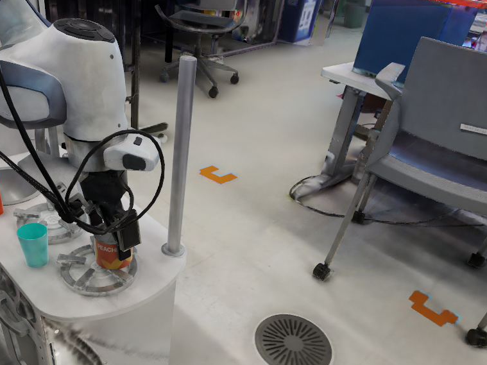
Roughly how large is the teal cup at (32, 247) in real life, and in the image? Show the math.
Actual size ≈ 7.8 cm
Endpoints: (32, 222), (32, 267)
Size in pixels = 267 - 222 = 45 px
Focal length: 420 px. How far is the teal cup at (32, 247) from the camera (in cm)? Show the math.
Depth = focal length * actual size / size in pixels = 420 * 7.8 / 45 = 72.8 cm
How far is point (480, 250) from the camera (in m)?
1.647
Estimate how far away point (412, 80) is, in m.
1.144
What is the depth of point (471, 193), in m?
1.159
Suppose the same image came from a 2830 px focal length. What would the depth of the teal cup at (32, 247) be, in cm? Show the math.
Depth = focal length * actual size / size in pixels = 2830 * 7.8 / 45 = 490.5 cm
